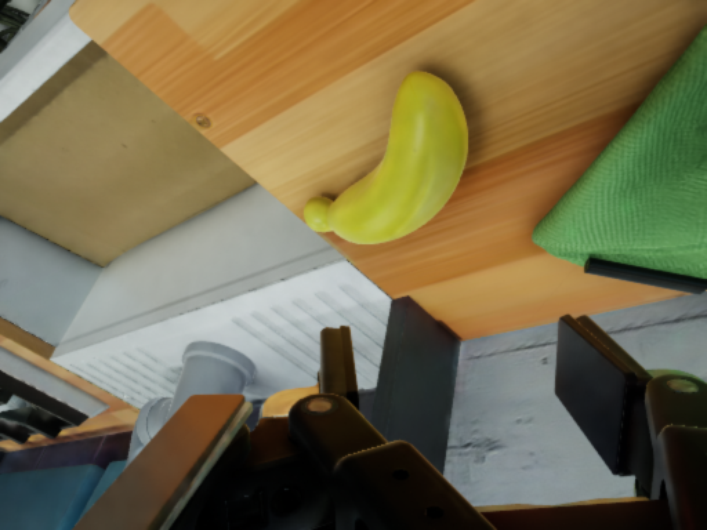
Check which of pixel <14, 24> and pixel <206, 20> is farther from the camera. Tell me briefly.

Pixel <14, 24> is farther.

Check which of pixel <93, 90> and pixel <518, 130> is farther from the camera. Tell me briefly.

Pixel <93, 90> is farther.

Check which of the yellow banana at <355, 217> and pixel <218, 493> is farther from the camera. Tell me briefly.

The yellow banana at <355, 217> is farther.

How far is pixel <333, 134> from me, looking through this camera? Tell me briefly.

I'd estimate 268 mm.

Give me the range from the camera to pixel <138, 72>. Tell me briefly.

The camera is 265 mm from pixel <138, 72>.

